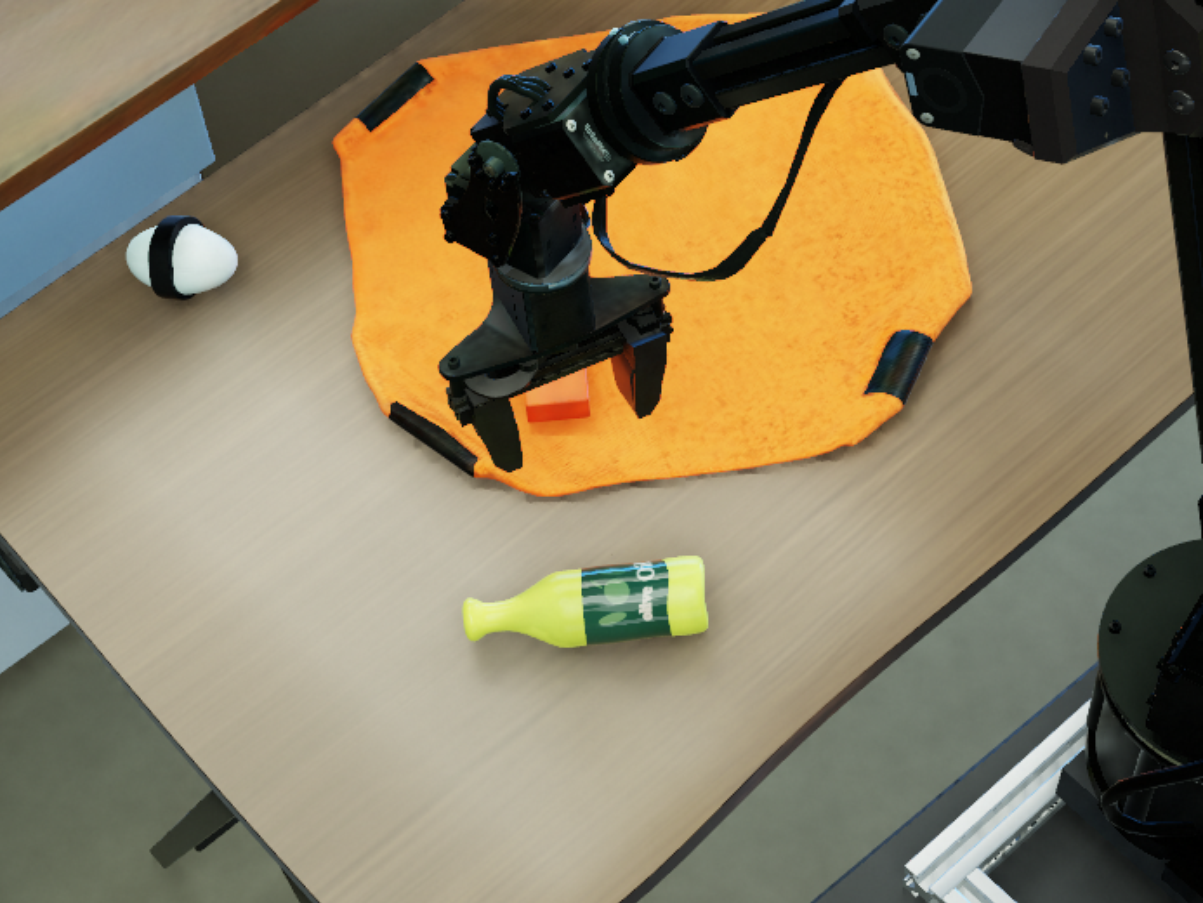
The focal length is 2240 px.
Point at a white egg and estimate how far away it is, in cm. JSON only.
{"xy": [186, 261], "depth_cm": 106.6}
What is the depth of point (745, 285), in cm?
107.1
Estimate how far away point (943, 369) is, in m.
1.039
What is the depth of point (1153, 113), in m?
0.608
